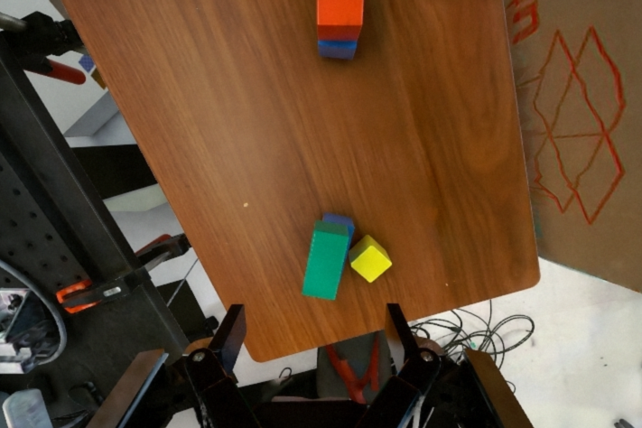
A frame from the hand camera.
point [524, 218] horizontal side vs hand: right
pre-approach gripper alignment for point [209, 55]: left 0.092m, up 0.171m
gripper lateral delta to the yellow cube: right 0.040m
vertical error from the gripper axis to point [524, 218], wrist view: up 0.026m
